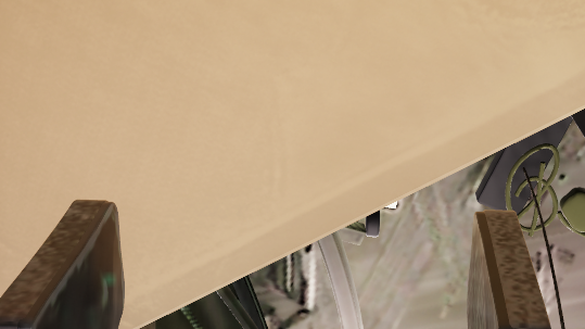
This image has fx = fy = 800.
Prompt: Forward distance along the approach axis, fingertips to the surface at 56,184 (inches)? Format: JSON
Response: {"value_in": 3.3}

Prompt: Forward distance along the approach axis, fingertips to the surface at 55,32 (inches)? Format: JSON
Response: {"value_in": 3.3}

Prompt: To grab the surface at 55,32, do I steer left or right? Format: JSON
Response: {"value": "left"}

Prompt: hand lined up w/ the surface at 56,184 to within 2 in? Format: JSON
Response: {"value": false}

